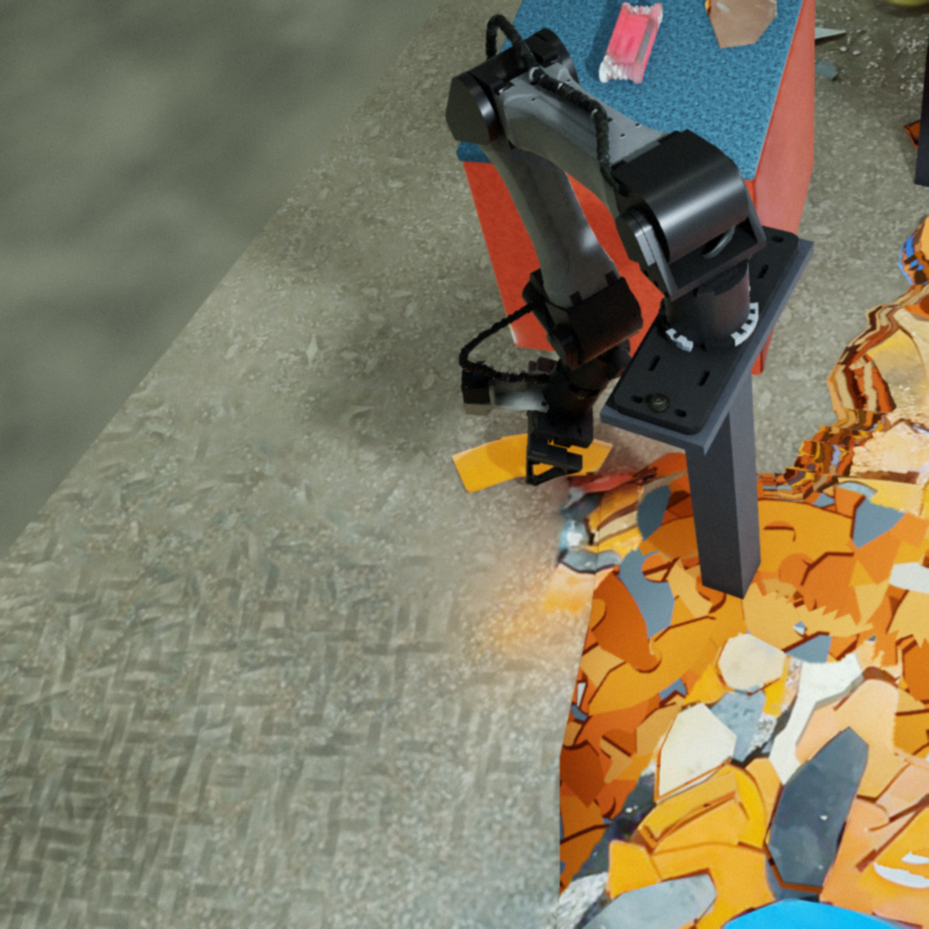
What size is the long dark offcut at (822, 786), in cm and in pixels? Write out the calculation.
Actual span ≈ 14.6 cm
Edge pixels: (789, 883), (841, 731)
Span in the image = √((841 − 789)² + (883 − 731)²) = 161 px
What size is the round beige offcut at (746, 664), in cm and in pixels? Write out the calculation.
Actual span ≈ 5.7 cm
Edge pixels: (722, 652), (776, 679)
Span in the image = √((776 − 722)² + (679 − 652)²) = 60 px
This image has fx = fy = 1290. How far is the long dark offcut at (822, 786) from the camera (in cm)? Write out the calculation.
Depth = focal length × actual span / span in the image = 1290 × 14.6 / 161 = 117.0 cm
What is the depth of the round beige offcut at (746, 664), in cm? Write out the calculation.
Depth = focal length × actual span / span in the image = 1290 × 5.7 / 60 = 122.5 cm
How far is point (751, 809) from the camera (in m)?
1.174
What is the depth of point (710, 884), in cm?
114.2
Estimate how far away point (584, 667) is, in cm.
130.2
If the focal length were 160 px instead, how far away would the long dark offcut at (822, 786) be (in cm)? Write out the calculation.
Depth = focal length × actual span / span in the image = 160 × 14.6 / 161 = 14.5 cm
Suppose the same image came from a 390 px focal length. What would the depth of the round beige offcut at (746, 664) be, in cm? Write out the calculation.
Depth = focal length × actual span / span in the image = 390 × 5.7 / 60 = 37.0 cm
